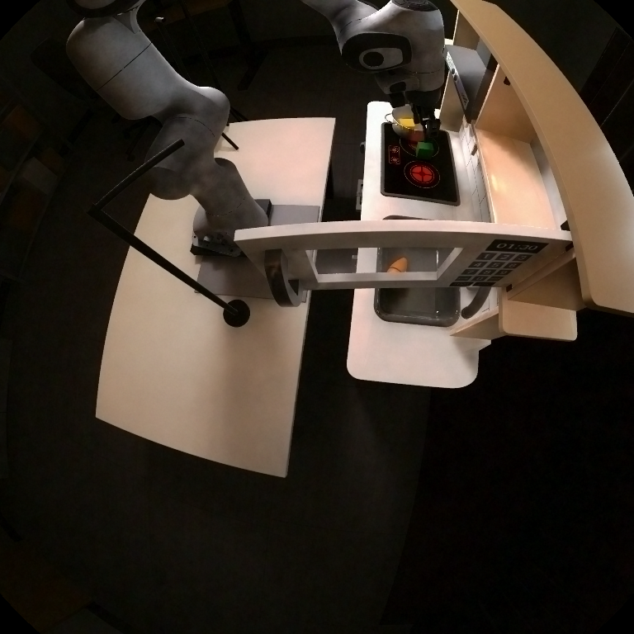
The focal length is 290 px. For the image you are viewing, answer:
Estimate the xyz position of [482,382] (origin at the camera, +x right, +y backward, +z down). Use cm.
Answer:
(65.8, -100.4, 26.1)

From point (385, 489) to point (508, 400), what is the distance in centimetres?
60.6

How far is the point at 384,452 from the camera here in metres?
0.99

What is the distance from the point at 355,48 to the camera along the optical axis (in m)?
0.30

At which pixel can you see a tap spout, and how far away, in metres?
(473,309), 0.436 metres

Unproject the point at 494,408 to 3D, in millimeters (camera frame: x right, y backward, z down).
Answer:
(714, -973, 366)

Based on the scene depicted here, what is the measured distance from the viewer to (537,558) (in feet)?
2.12

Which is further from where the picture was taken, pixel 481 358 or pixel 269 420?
pixel 481 358

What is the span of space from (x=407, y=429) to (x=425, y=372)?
596 mm

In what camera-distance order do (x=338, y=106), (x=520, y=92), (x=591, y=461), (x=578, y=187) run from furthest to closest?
(x=338, y=106), (x=591, y=461), (x=520, y=92), (x=578, y=187)

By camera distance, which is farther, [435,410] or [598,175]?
[435,410]

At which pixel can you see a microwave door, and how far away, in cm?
[285,246], 20.3 cm

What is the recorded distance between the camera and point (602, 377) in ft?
2.34

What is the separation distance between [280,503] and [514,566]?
113.1 cm

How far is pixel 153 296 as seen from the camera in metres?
0.76

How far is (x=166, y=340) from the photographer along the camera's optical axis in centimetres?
72.3

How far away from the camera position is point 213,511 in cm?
99.2

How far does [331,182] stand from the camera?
1140 millimetres

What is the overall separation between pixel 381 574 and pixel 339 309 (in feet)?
3.82
